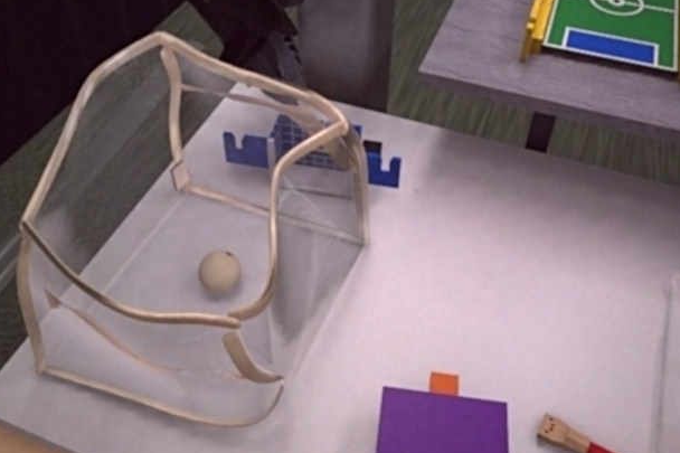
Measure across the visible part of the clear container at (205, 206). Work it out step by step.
True size ≈ 28.4 cm
Endpoints: (118, 395), (266, 76)
Apparent size = sqrt((266 - 118)^2 + (395 - 76)^2) = 352 px
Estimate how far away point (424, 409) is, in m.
0.536
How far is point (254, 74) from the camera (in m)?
0.576
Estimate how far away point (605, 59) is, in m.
0.688
